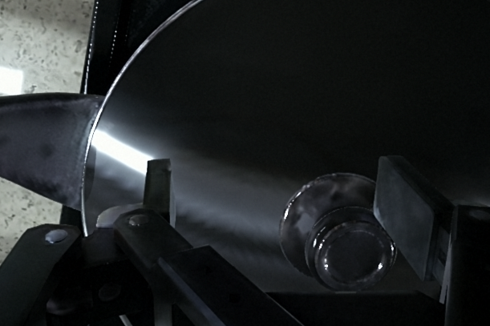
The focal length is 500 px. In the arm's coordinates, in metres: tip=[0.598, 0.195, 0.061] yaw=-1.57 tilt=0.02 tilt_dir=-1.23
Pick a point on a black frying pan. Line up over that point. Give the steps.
Black frying pan: at (58, 134)
Spot straight below the gripper: (240, 111)
Error right in the picture ≈ -0.091 m
Error up in the picture ≈ -0.016 m
Picture right, in the arm's axes = (cos(yaw), sin(yaw)) = (cos(-1.57), sin(-1.57)) = (0.001, -1.000)
Picture up, in the arm's axes = (-sin(yaw), cos(yaw)) = (1.000, 0.001)
Move = error right × picture right + error up × picture up = -0.091 × (0.001, -1.000) + (-0.016) × (1.000, 0.001) = (-0.016, 0.091) m
Target = tip + move = (0.598, 0.195) + (-0.016, 0.091) = (0.582, 0.286) m
Distance to move = √((-0.016)² + 0.091²) = 0.092 m
Lined up to begin with (within 0.02 m)? 0.092 ≥ 0.02, so no
